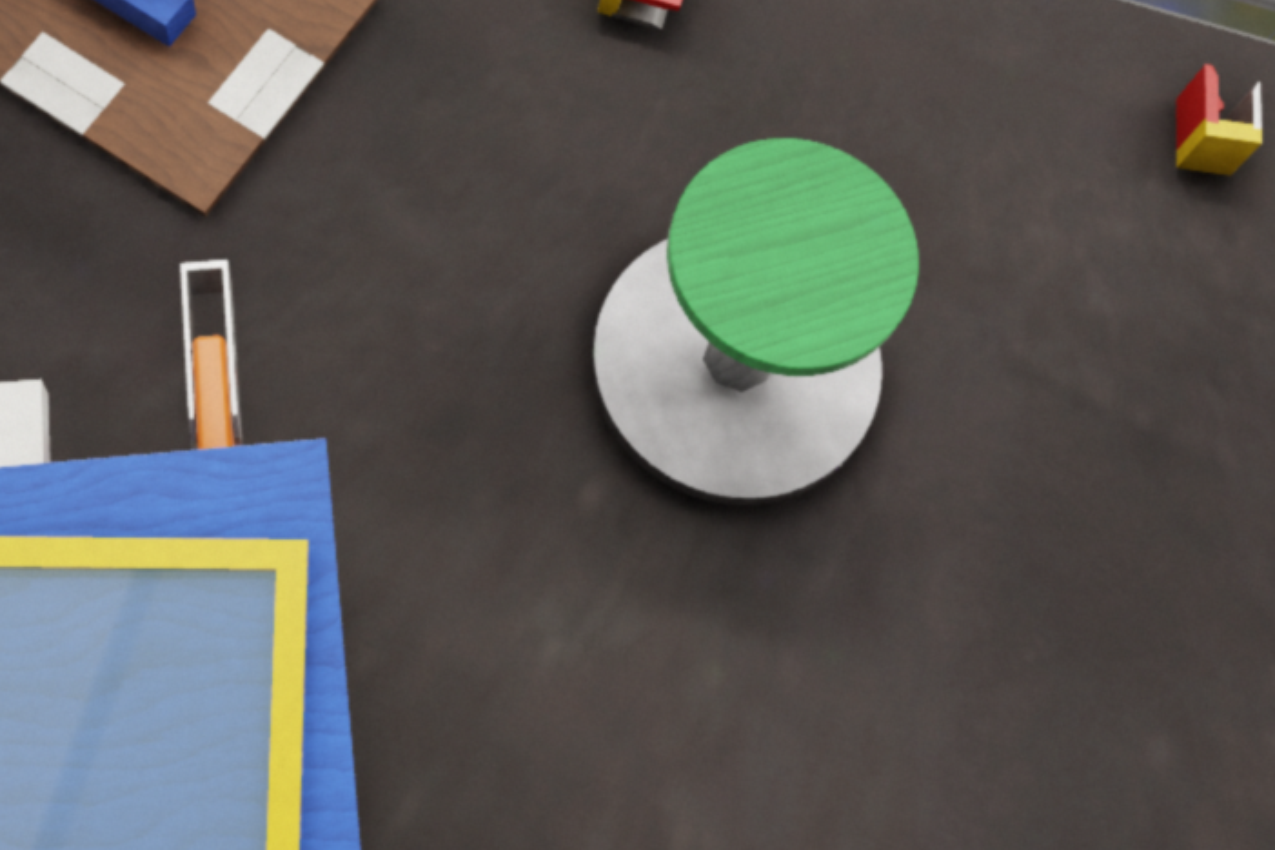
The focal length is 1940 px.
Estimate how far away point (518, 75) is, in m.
0.690
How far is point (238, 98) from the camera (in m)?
0.677
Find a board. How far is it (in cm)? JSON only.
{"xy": [77, 33], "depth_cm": 68.4}
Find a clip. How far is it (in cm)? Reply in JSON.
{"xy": [1205, 135], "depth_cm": 66.3}
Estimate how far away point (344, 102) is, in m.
0.683
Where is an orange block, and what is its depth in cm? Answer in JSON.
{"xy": [211, 404], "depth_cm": 57.0}
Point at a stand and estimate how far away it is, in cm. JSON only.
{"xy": [751, 407], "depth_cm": 63.6}
